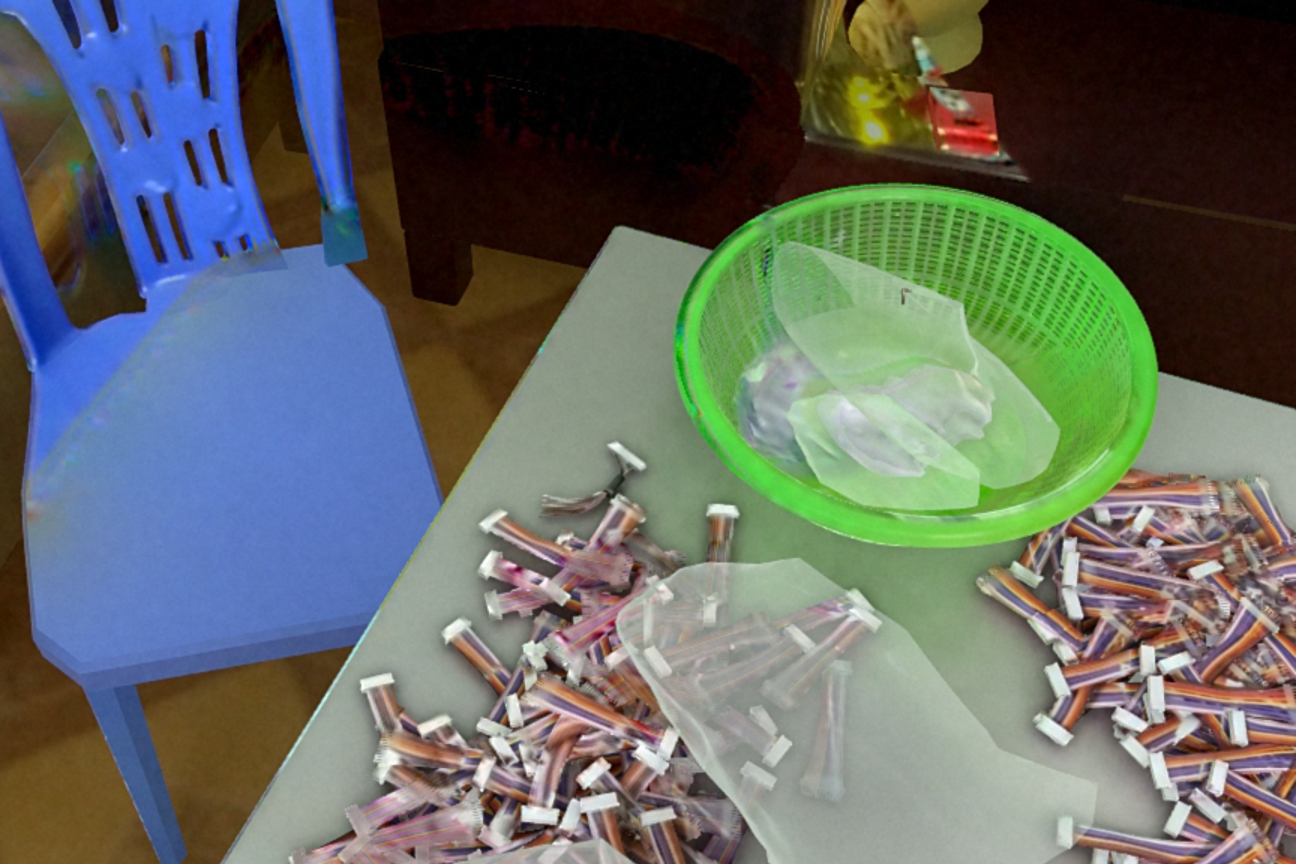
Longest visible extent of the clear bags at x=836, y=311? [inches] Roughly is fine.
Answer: about 9 inches
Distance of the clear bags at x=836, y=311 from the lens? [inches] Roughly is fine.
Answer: about 38 inches
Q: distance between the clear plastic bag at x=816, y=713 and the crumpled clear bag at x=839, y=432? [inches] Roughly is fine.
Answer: about 8 inches
